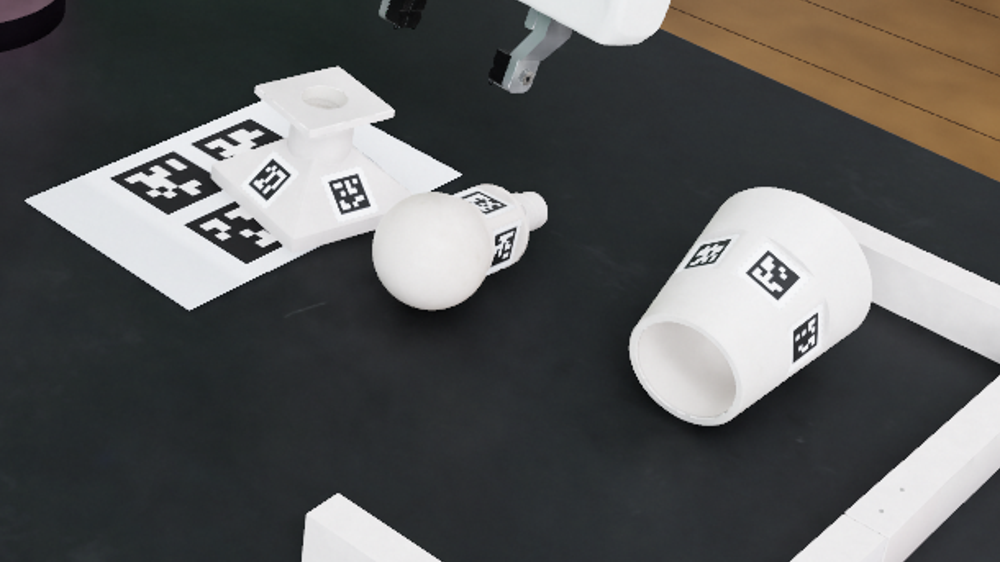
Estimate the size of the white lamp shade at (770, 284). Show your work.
Actual span ≈ 12.2 cm
Edge pixels: (655, 399), (837, 218)
Span in pixels = √((837 − 655)² + (399 − 218)²) = 257 px
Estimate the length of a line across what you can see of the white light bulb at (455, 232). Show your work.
Actual span ≈ 5.1 cm
Edge pixels: (425, 191), (488, 275)
Span in pixels = √((488 − 425)² + (275 − 191)²) = 105 px
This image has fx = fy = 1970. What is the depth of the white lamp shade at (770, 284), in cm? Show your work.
Depth = focal length × actual span / span in pixels = 1970 × 12.2 / 257 = 93.5 cm
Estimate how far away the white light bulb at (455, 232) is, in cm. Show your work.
Depth = focal length × actual span / span in pixels = 1970 × 5.1 / 105 = 95.7 cm
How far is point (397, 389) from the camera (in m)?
0.929
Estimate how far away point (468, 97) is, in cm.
118.6
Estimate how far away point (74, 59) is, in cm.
119.6
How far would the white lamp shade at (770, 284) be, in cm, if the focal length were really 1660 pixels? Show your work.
Depth = focal length × actual span / span in pixels = 1660 × 12.2 / 257 = 78.8 cm
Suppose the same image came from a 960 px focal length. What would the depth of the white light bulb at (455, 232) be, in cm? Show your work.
Depth = focal length × actual span / span in pixels = 960 × 5.1 / 105 = 46.6 cm
